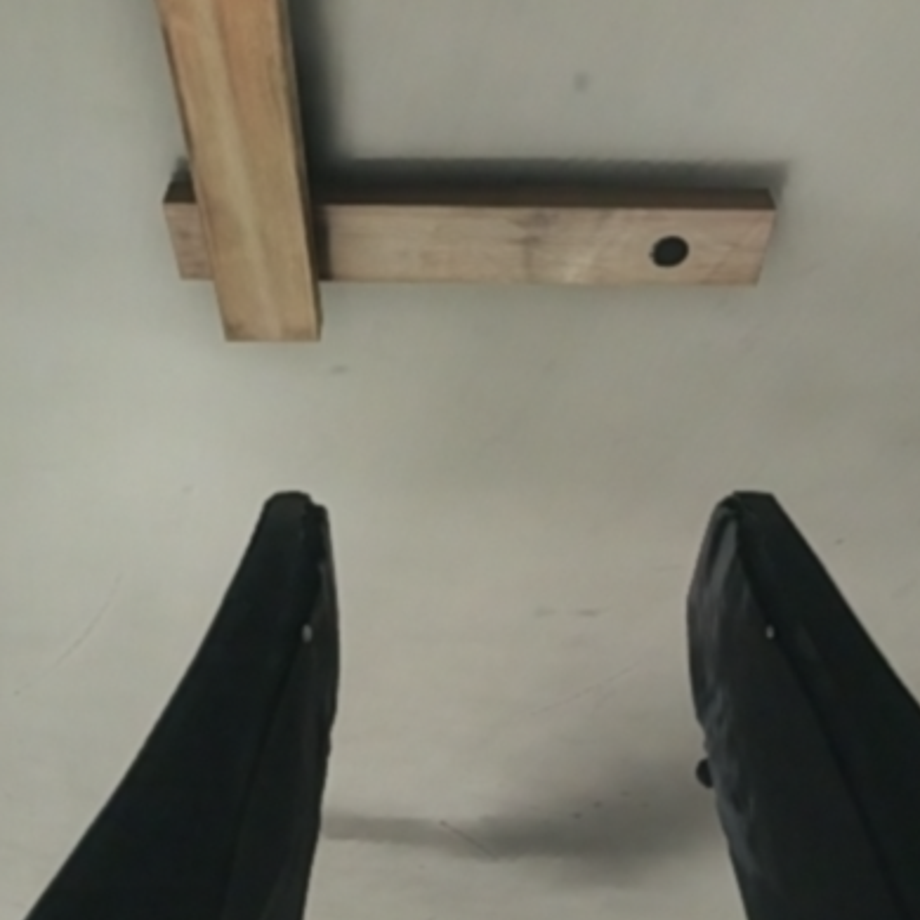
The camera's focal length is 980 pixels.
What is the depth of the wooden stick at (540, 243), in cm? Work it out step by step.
Actual size ≈ 1.9 cm
Endpoints: (540, 284), (541, 186)
Apparent size = sqrt((541 - 540)^2 + (284 - 186)^2) = 98 px
Distance = focal length * actual size / apparent size = 980 * 1.9 / 98 = 19.0 cm
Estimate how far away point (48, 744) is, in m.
0.34
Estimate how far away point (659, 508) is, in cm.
24.4
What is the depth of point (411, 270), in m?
0.18
